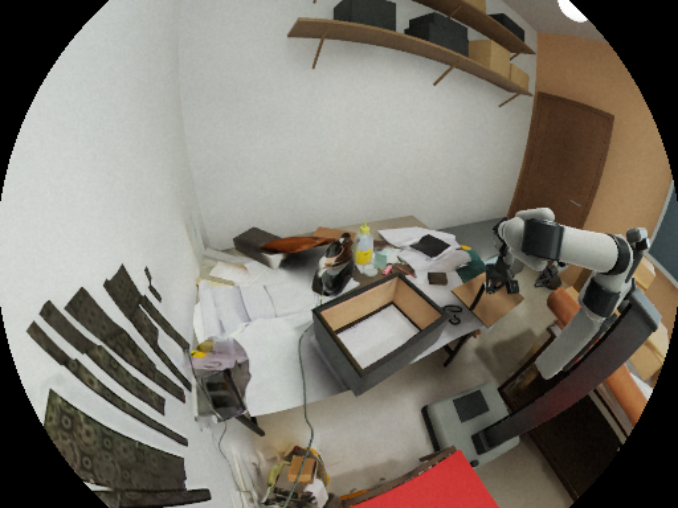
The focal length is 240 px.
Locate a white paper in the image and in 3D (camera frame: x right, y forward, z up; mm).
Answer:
(453, 258), at (592, 1123, -24)

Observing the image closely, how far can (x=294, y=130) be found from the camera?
123.9cm

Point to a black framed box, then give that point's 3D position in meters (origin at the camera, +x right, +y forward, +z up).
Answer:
[379, 298], at (0.152, 0.870, -0.167)

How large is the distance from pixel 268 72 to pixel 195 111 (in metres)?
0.453

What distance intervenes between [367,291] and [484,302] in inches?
22.54

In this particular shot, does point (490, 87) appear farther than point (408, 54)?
Yes

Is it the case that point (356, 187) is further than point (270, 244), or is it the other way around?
point (356, 187)

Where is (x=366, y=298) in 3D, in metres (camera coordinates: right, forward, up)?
(0.096, 0.820, -0.157)

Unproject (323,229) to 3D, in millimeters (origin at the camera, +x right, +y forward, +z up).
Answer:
(-90, 1391, 145)

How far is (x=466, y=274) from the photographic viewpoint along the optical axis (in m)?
1.073

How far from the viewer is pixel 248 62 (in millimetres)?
910

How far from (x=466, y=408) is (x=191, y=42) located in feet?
8.078

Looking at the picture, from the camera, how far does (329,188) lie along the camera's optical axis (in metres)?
1.541

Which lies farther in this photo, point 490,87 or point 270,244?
point 490,87

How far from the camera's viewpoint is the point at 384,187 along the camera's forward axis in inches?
66.58

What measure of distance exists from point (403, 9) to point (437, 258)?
1.655 meters

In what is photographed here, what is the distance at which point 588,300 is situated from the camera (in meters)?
0.312

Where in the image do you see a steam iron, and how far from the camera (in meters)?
(342, 271), 0.995 meters

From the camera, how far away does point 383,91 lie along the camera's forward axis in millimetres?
1263

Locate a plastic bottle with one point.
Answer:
(360,258)

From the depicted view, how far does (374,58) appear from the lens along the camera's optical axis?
1109mm
